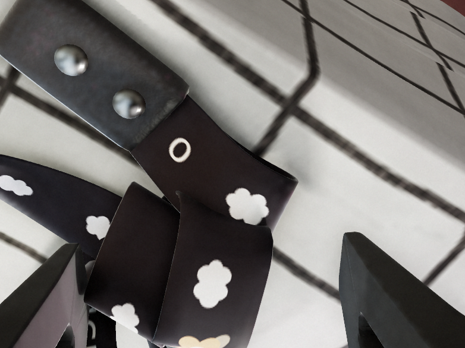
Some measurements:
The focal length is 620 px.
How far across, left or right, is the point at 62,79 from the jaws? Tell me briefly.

Something like 0.027 m left.

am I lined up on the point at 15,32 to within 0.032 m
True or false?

False.

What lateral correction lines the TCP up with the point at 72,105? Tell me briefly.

Maybe 0.026 m left.

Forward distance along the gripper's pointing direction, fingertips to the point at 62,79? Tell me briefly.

0.012 m from the fingertips.

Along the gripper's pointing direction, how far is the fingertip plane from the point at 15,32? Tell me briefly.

Looks like 0.012 m.

